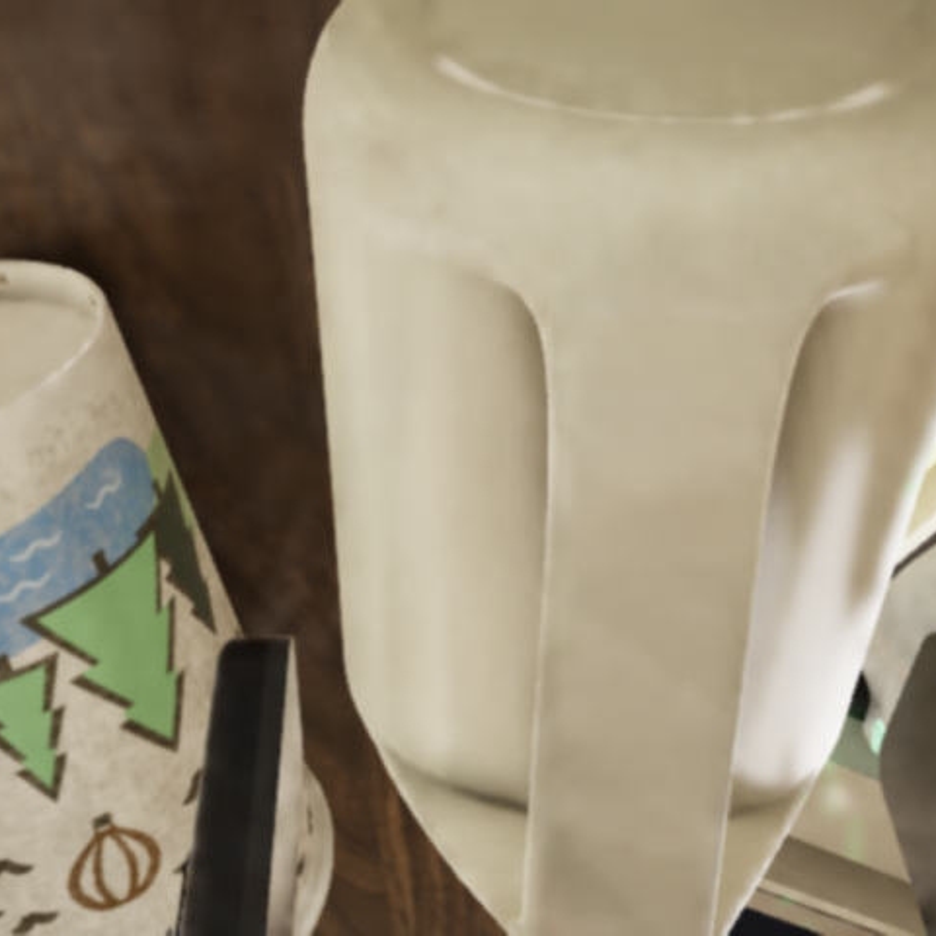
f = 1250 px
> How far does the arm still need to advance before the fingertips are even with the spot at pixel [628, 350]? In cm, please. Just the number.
1.0
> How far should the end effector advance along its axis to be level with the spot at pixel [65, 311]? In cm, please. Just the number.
8.6
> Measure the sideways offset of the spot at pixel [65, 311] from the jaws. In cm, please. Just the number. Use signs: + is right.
-7.0
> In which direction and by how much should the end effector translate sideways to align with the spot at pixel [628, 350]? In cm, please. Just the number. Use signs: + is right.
0.1
